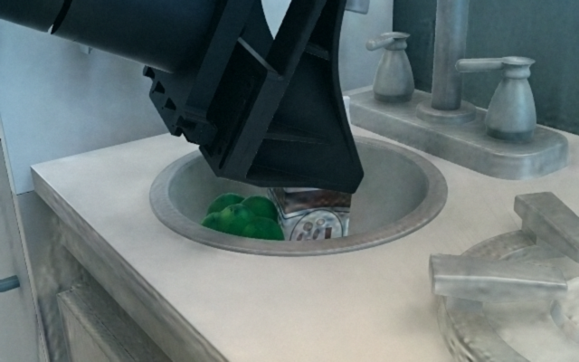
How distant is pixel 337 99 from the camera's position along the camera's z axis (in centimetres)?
29.8

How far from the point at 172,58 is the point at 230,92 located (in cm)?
2.8

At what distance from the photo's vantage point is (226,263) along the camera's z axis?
0.296 m

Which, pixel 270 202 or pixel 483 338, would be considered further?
pixel 270 202

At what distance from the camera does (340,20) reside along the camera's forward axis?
0.885 feet

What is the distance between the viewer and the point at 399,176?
404 millimetres

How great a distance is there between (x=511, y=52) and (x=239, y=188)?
0.205 metres

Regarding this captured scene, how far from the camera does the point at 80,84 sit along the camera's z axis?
41.1 centimetres

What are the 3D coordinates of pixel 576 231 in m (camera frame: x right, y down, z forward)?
(0.112, 0.020, 0.268)

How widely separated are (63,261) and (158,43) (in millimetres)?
214

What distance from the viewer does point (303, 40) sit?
0.265 m

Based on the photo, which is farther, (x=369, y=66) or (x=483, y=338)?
(x=369, y=66)

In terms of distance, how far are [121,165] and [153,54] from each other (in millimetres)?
134

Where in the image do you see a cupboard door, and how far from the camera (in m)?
(87, 342), 0.402 m

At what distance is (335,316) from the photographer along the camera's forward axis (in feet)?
0.846

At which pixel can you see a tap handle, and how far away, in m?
(387, 82), 0.453 m

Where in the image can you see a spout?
(451, 36)

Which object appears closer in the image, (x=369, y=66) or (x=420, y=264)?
(x=420, y=264)

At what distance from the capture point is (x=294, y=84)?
0.962 ft

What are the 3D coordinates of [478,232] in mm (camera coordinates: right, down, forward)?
(87, 24, 316)
